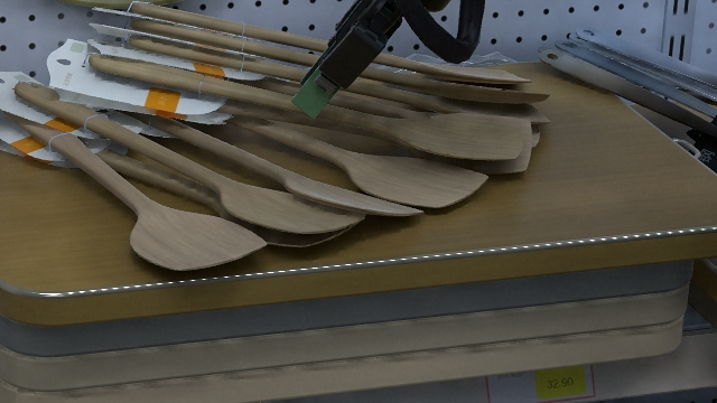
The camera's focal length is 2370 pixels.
Estimate how far from the lens pixel column 403, row 236 is. Use meters. 1.75 m.
Work out how far pixel column 373, row 85 is from the camera's viewpoint. Use meters. 1.96 m.
Find the depth of the beige board at column 620, row 347. Use meters. 1.82 m.
how far away is pixel column 254, row 168 from the camera in this shot
Use meters. 1.83 m.
Please verify whether the lens is less than 3 m from pixel column 662, row 376. Yes or no? Yes.
From where this photo was taken, how far away is pixel column 541, row 175? Use meters. 1.88 m.
What's the depth of pixel column 103, row 373 in this frame? Use meters. 1.68 m.
